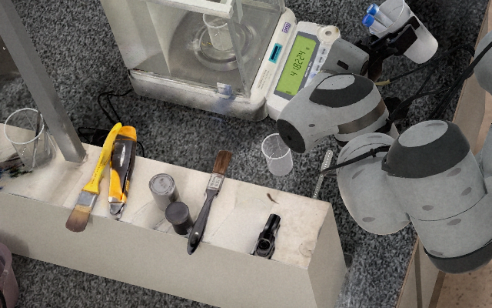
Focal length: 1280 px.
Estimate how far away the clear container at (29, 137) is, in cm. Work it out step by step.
Physical size ≈ 10.4 cm
Endpoints: (16, 110), (44, 167)
Size in the image = sqrt((44 - 16)^2 + (167 - 110)^2) = 64 px
Distance from the camera = focal length * physical size / size in the image = 1280 * 10.4 / 64 = 208.0 cm
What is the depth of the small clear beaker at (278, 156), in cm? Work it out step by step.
Physical size ≈ 7.9 cm
Endpoints: (270, 134), (285, 174)
Size in the image = sqrt((285 - 270)^2 + (174 - 134)^2) = 43 px
Distance from the camera = focal length * physical size / size in the image = 1280 * 7.9 / 43 = 235.2 cm
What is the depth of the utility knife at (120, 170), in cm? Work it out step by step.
Physical size ≈ 3.7 cm
Endpoints: (109, 168), (132, 172)
Size in the image = sqrt((132 - 109)^2 + (172 - 168)^2) = 23 px
Distance from the camera = focal length * physical size / size in the image = 1280 * 3.7 / 23 = 205.9 cm
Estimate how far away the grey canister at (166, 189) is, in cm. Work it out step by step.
Physical size ≈ 4.1 cm
Endpoints: (152, 196), (176, 185)
Size in the image = sqrt((176 - 152)^2 + (196 - 185)^2) = 26 px
Distance from the camera = focal length * physical size / size in the image = 1280 * 4.1 / 26 = 201.8 cm
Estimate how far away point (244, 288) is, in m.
2.068
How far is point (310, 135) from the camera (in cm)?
206.0
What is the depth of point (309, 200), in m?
1.985
